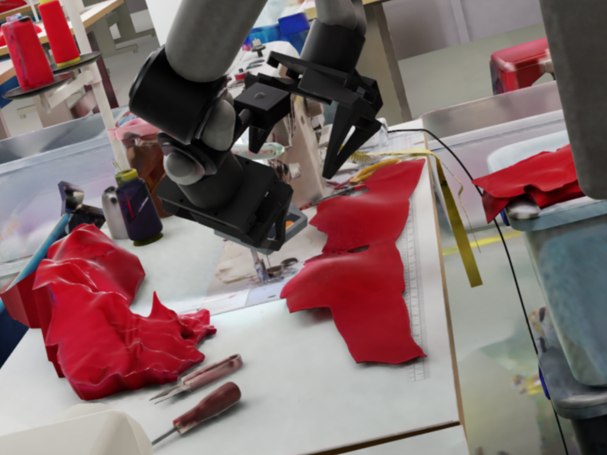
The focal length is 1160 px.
Check if the white thread stand located at (87, 76) is closer to camera than the pink thread snips located at (201, 375). Answer yes or no.
no
Check: the red thread cone located at (50, 11) nearer than 1 m to camera? Answer yes or no.
no
Give the depth of the dark purple thread cone located at (137, 210) relative to the camera. I need it in metres. Leave out the unit.
1.74
The yellow tape measure located at (455, 215) is how far from the camera? I need it in metres. Leave out the unit.
1.81
Can you tell me whether point (101, 383) or point (104, 267) is closer to the camera?
point (101, 383)
